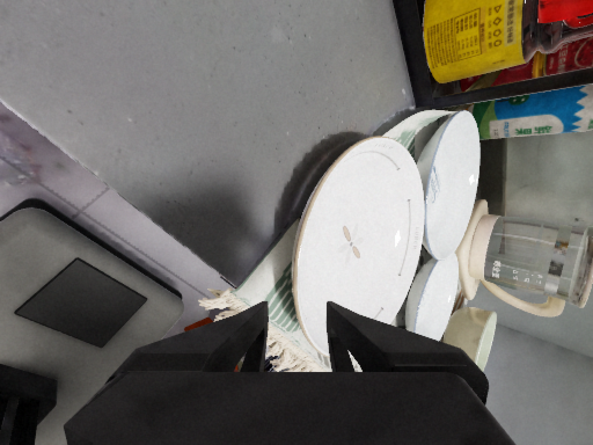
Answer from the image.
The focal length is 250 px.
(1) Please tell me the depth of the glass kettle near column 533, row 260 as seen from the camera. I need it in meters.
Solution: 0.43 m.
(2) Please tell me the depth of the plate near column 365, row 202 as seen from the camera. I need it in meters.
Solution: 0.24 m.
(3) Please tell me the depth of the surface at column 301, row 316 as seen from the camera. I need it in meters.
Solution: 0.16 m.
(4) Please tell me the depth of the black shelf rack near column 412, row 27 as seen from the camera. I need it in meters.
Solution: 0.24 m.
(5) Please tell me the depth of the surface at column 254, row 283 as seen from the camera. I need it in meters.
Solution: 0.18 m.
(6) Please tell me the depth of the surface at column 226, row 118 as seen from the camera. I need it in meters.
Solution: 0.15 m.
